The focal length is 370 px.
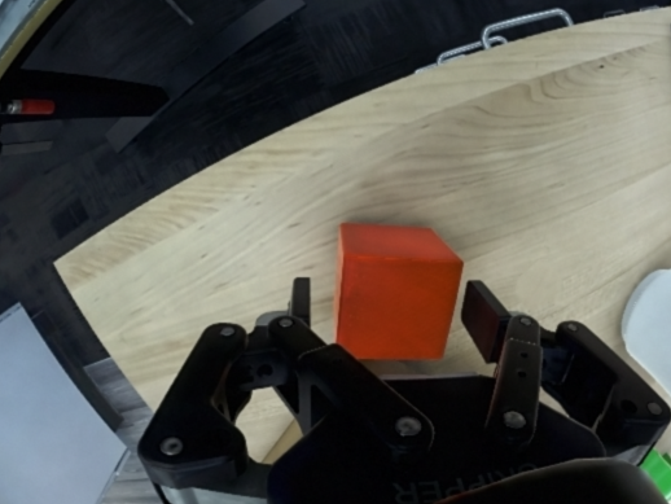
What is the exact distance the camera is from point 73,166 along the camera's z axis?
3.332ft

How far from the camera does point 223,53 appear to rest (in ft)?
2.781

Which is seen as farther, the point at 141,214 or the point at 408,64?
the point at 408,64

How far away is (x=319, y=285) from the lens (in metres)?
0.209

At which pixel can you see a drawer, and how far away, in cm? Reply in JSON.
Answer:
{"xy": [513, 21], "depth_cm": 25.6}

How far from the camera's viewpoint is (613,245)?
20.3cm

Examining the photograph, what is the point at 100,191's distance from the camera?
41.26 inches

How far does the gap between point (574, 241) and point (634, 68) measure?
0.414 ft

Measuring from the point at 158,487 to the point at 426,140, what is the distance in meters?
0.185

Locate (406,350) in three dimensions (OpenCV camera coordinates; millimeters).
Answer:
(32, 45, 162)

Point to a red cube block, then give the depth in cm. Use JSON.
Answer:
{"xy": [416, 312], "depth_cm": 15.5}

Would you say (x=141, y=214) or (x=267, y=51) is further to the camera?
(x=267, y=51)

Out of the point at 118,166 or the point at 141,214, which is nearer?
the point at 141,214

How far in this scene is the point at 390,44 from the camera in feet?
3.040

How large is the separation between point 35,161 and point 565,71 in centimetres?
149.8

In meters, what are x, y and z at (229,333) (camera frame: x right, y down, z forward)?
(-0.032, 0.025, 0.108)

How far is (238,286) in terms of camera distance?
0.209m

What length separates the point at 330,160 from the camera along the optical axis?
0.186 meters

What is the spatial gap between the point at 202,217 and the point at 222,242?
0.060ft
